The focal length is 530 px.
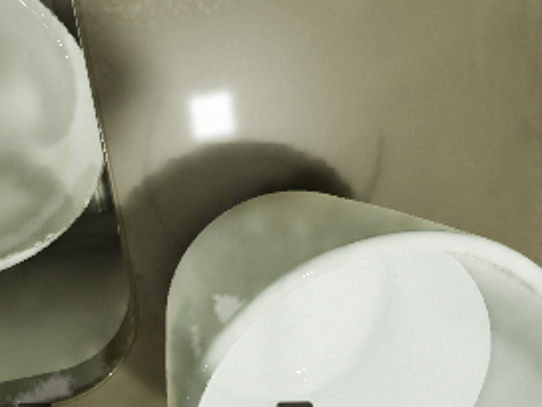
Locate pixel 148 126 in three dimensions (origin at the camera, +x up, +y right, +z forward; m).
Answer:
(0.022, -0.038, 0.153)

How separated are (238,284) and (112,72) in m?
0.076

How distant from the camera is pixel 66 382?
0.577 ft

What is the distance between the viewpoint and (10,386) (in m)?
0.175

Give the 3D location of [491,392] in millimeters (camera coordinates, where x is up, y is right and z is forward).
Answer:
(-49, 52, 150)

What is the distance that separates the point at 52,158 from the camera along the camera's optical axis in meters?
0.286

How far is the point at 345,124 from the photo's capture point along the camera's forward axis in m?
0.173

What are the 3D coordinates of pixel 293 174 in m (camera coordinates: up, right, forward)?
(0.009, 0.003, 0.172)

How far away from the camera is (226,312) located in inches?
4.05

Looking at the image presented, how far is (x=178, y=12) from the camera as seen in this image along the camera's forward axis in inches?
5.84

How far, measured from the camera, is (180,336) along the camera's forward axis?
0.119 m

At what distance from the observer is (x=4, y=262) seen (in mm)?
208

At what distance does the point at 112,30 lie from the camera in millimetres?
144
